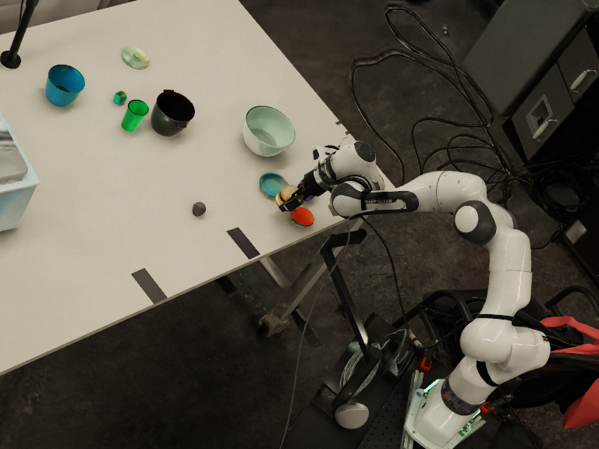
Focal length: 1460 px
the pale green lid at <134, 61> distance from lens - 439 cm
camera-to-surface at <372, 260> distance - 546 cm
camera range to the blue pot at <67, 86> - 420 cm
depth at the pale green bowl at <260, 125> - 443 cm
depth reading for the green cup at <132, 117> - 416 cm
